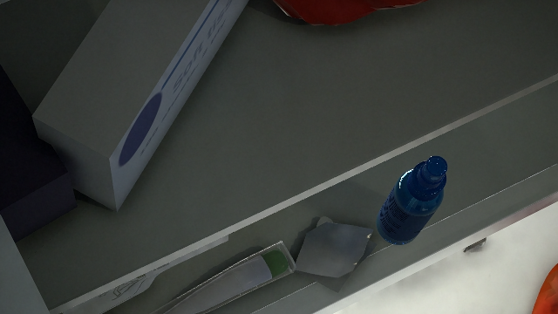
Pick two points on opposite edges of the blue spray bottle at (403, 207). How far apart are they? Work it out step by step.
True size: about 3.1 cm
Opposite edges: (387, 197), (427, 223)
Apparent size = sqrt((427 - 387)^2 + (223 - 197)^2) = 48 px
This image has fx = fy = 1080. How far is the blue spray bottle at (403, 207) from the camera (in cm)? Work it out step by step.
Distance = focal length * true size / apparent size = 1080 * 3.1 / 48 = 69.8 cm
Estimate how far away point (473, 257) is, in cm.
133.1
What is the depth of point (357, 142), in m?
0.516
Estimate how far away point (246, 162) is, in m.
0.507
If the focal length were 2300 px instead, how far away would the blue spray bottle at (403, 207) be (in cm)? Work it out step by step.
Distance = focal length * true size / apparent size = 2300 * 3.1 / 48 = 148.5 cm
